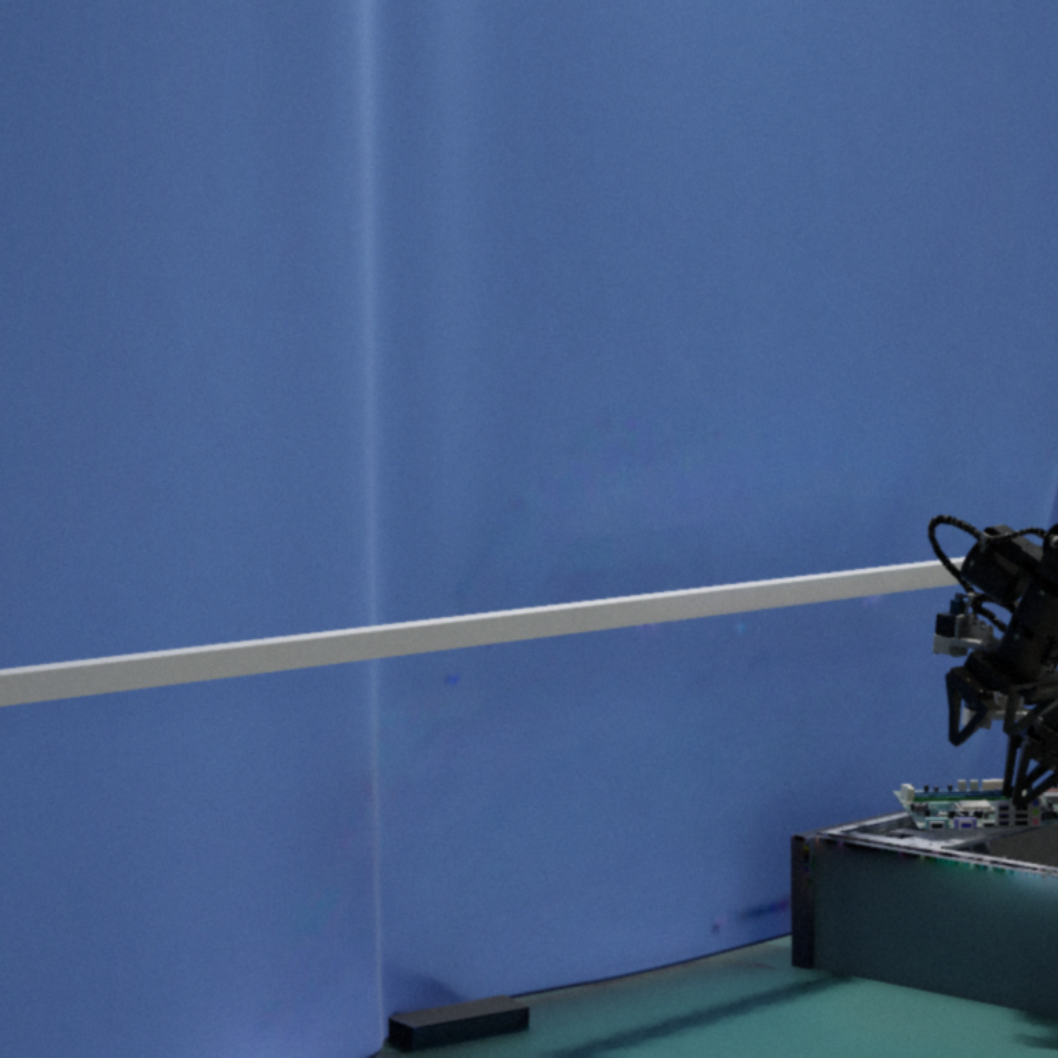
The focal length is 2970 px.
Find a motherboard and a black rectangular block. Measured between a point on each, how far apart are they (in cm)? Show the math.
Motherboard: pixel (962, 813), depth: about 359.3 cm
Black rectangular block: pixel (482, 1024), depth: about 319.6 cm
Gap across the image: about 58.2 cm
Depth gap = 359.3 - 319.6 = 39.7 cm
Straight-line distance = sqrt(gap across the image^2 + depth gap^2) = sqrt(58.2^2 + 39.7^2) = 70.5 cm
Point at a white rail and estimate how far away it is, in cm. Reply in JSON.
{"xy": [801, 591], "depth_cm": 342.3}
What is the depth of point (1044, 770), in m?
3.583
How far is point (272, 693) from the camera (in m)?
2.969
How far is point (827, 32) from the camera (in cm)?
364.2
